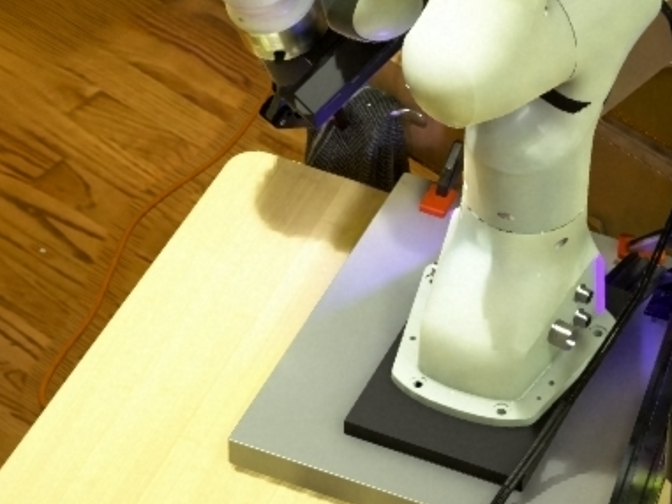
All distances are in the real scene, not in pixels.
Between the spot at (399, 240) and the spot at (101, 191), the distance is 4 feet.
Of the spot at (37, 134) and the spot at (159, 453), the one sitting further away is the spot at (37, 134).
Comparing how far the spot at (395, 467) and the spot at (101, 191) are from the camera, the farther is the spot at (101, 191).
